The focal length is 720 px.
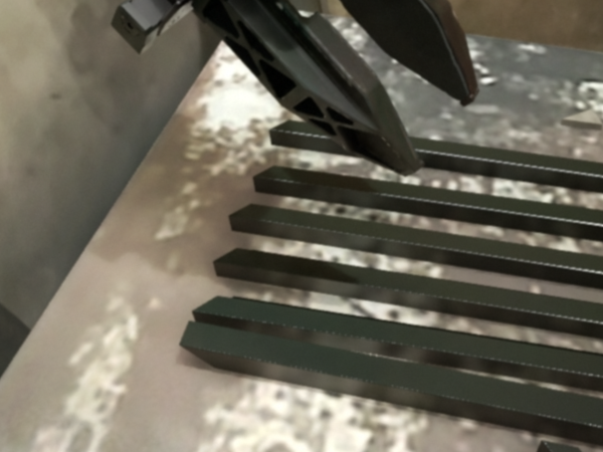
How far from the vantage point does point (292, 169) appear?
301 millimetres

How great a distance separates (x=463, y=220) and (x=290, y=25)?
131mm

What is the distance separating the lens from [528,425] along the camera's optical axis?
0.758 ft

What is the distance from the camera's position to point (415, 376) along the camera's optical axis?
0.236 meters

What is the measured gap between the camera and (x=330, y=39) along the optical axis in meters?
0.188

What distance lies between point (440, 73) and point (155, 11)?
0.088 m

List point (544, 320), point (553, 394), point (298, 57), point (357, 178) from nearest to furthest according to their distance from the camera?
point (298, 57), point (553, 394), point (544, 320), point (357, 178)

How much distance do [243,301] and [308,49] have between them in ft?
0.345

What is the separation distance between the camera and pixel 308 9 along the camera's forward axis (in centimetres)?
102.4

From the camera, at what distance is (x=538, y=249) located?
0.874 ft

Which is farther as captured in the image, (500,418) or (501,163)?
(501,163)

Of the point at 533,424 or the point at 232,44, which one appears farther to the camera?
the point at 533,424

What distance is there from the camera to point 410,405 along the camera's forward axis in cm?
24.1

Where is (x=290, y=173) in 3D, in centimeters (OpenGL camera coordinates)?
(-0.5, 2.2, -29.9)

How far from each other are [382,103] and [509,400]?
0.103 meters

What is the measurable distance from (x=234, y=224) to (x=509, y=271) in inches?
4.26

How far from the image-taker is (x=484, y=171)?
0.302 meters

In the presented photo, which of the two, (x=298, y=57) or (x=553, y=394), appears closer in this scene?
(x=298, y=57)

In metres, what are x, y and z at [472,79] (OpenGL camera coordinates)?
(0.053, 0.045, -0.221)

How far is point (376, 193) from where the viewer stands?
0.949ft

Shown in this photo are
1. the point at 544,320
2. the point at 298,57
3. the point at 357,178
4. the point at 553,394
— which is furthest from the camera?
the point at 357,178

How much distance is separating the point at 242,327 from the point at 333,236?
0.050 meters

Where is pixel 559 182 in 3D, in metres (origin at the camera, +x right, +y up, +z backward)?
(0.106, 0.018, -0.295)
